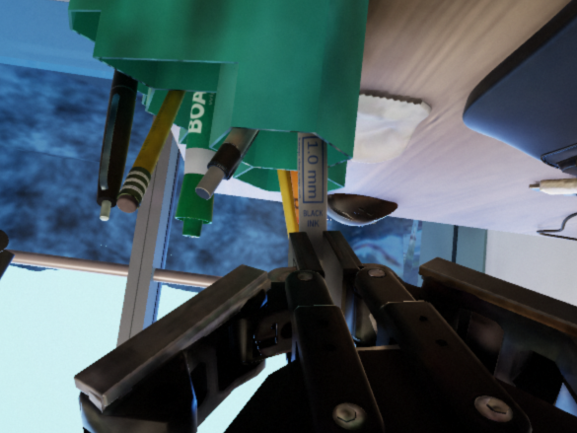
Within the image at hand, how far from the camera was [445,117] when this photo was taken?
33.5 cm

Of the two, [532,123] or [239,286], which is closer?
[239,286]

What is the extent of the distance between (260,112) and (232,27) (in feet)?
0.117

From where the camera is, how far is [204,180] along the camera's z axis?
0.455 ft

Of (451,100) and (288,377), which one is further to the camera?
(451,100)

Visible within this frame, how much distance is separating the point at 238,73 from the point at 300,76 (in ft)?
0.074

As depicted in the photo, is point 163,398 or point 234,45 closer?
point 163,398

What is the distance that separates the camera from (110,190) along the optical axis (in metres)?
0.146

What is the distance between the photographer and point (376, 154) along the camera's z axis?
37.1 cm

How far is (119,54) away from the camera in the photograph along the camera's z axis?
15.8cm

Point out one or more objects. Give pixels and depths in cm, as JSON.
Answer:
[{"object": "yellow pencil", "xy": [141, 172], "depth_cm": 14.1}, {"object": "black computer mouse", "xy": [366, 207], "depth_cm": 61.6}, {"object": "black pen", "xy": [124, 95], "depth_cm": 17.1}, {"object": "white cable", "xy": [551, 187], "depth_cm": 45.4}]

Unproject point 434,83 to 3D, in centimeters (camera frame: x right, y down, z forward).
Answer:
(9.2, -8.5, 28.5)

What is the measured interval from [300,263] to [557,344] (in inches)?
2.80

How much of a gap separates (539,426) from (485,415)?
0.015 meters

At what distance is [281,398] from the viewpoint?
0.084 m

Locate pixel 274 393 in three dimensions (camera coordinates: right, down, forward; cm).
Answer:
(-0.3, 3.7, 8.6)

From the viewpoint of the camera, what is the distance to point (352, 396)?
7.6 centimetres

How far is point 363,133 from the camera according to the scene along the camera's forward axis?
35.1cm
